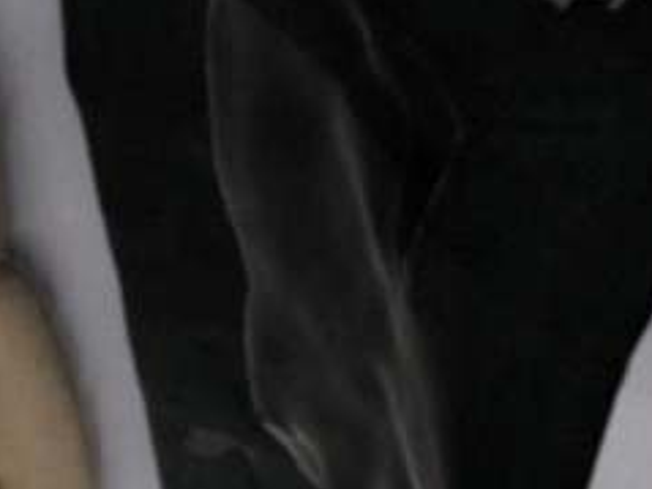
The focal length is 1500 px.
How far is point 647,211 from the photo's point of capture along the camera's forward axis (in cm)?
13.5

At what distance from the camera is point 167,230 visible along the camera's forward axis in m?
0.32

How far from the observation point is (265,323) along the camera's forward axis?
22.4cm

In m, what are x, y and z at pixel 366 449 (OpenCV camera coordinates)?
(0.006, 0.028, 0.202)

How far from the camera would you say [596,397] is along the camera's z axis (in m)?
0.14

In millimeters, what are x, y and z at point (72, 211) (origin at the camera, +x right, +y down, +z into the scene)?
(-55, -7, 333)

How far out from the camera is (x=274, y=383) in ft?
0.75

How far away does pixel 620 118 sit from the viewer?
0.448 ft

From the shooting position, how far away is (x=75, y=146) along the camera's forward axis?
0.32 metres

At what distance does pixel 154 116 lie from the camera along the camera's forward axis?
296mm

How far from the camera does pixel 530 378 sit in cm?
14.0
